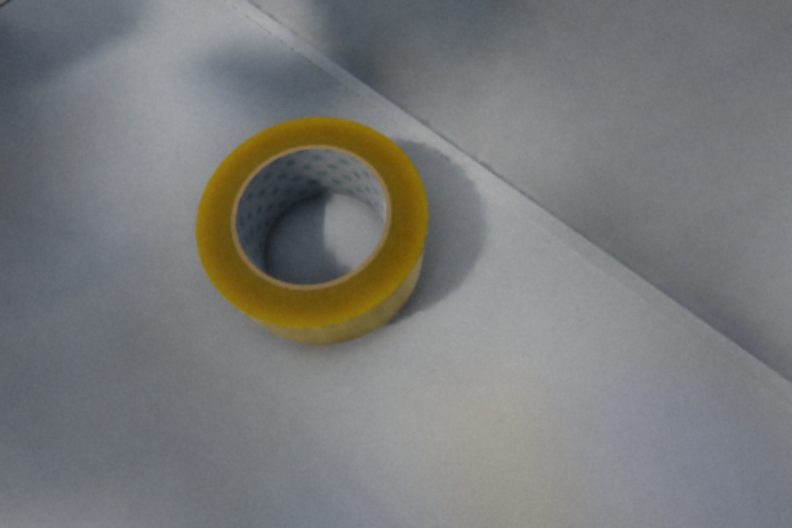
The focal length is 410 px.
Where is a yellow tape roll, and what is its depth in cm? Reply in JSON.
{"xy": [299, 312], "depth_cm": 19.0}
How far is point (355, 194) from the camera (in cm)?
25.3
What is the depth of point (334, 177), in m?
0.242
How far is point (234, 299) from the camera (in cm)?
19.4
